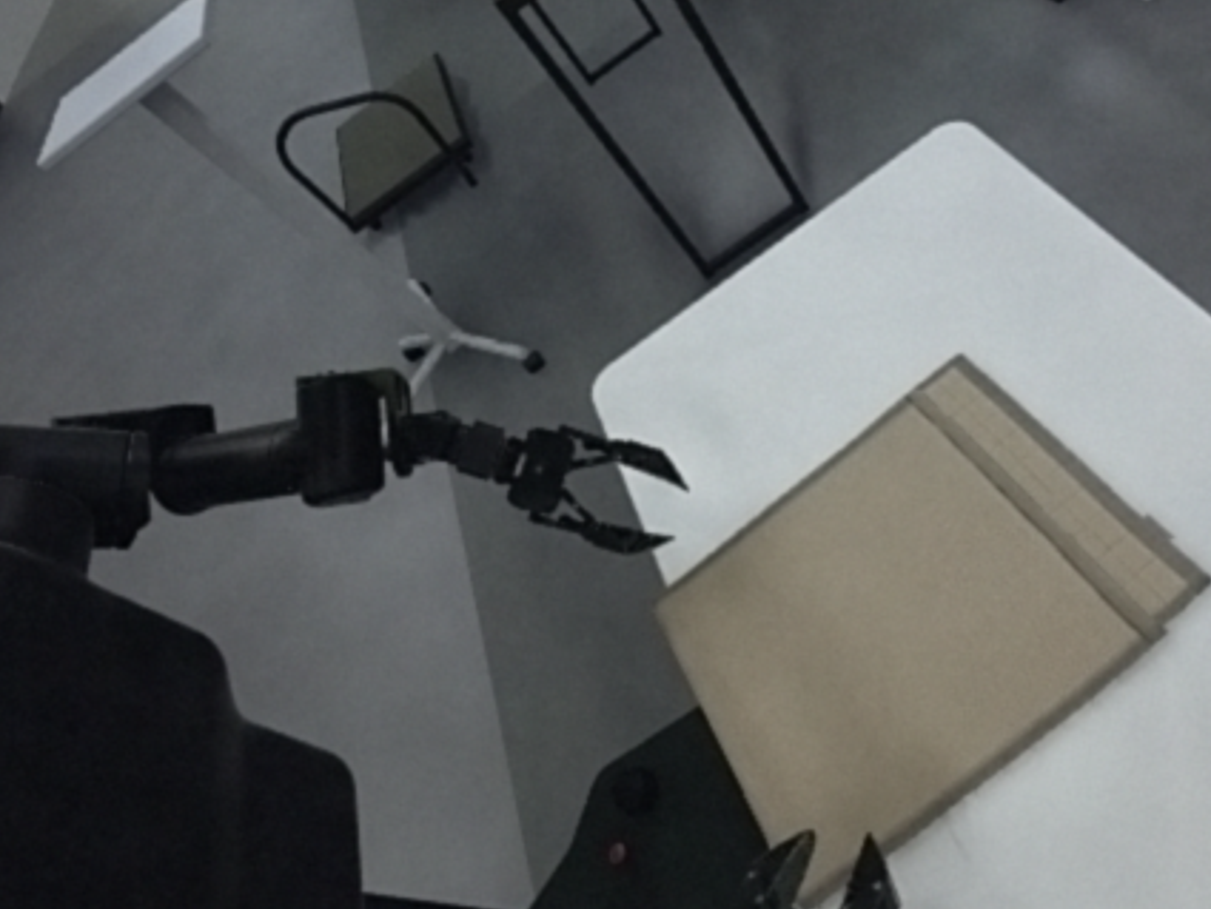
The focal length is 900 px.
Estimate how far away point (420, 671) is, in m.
2.12
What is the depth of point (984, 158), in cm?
108.8
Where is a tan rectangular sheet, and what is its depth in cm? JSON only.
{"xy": [844, 585], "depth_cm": 86.8}
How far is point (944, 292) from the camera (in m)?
1.01
